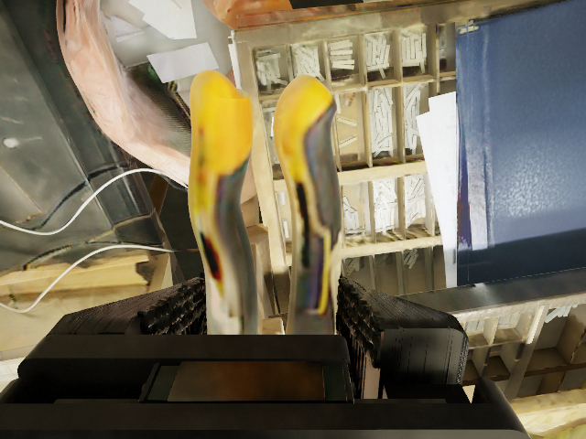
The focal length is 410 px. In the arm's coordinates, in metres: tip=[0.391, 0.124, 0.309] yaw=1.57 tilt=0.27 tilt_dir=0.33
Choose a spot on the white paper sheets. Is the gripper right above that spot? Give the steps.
White paper sheets: at (444, 123)
Where the gripper would land: (257, 68)
Error right in the picture ≈ 0.196 m
Error up in the picture ≈ -0.050 m
Picture right, in the arm's axes = (cos(yaw), sin(yaw)) = (cos(1.57), sin(1.57)) = (0.001, 1.000)
Picture up, in the arm's axes = (-sin(yaw), cos(yaw)) = (-1.000, 0.001)
Move = error right * picture right + error up * picture up = 0.196 * (0.001, 1.000) + (-0.050) * (-1.000, 0.001) = (0.050, 0.196) m
New position = tip + move = (0.391, 0.124) + (0.050, 0.196) = (0.441, 0.320) m
Distance to move = sqrt(0.050^2 + 0.196^2) = 0.202 m
Lined up (within 0.02 m)? 0.202 >= 0.02, so no
